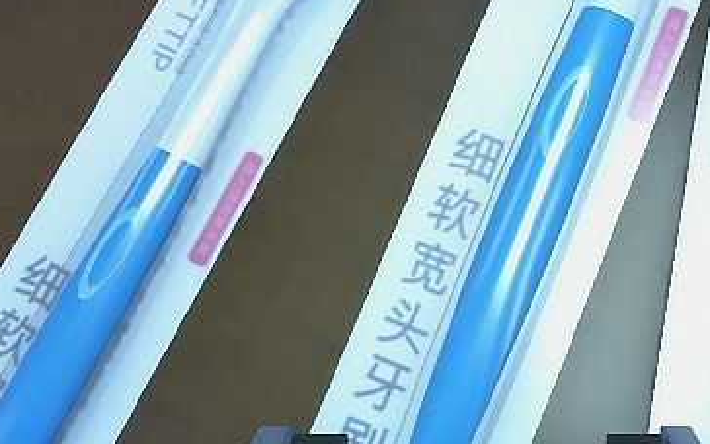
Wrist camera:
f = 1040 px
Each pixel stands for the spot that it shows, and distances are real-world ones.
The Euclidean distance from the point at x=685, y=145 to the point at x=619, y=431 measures 59 millimetres.
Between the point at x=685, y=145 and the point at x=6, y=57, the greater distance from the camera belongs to the point at x=6, y=57.
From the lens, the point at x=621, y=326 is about 199 millimetres away.
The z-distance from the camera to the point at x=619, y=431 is 195 millimetres.
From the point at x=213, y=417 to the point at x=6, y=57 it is 95 millimetres.
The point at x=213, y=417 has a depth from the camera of 214 millimetres.
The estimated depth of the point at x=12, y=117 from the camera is 239 millimetres.
